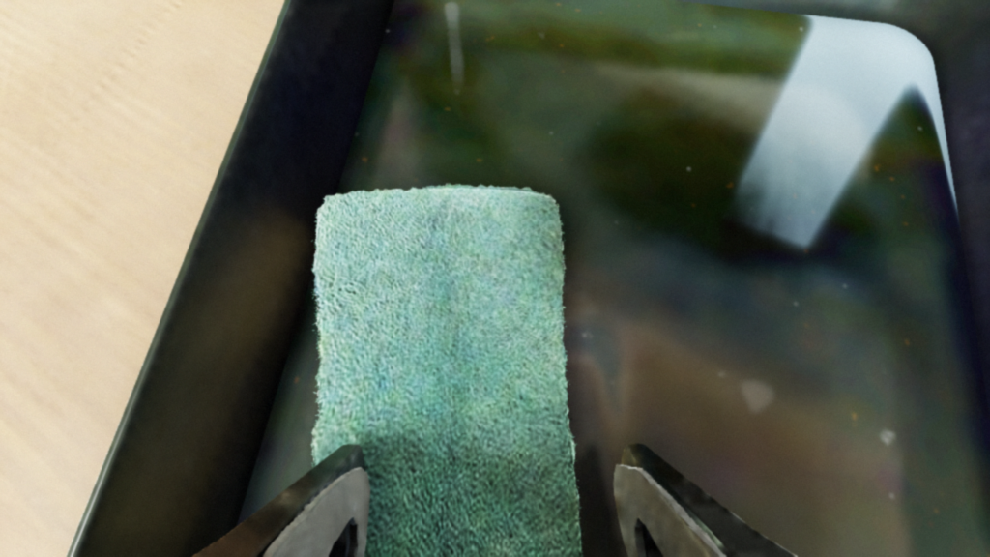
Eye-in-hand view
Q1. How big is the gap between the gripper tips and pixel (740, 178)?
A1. About 104 mm.

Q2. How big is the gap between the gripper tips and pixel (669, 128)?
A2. About 107 mm.

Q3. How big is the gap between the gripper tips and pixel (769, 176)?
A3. About 110 mm.

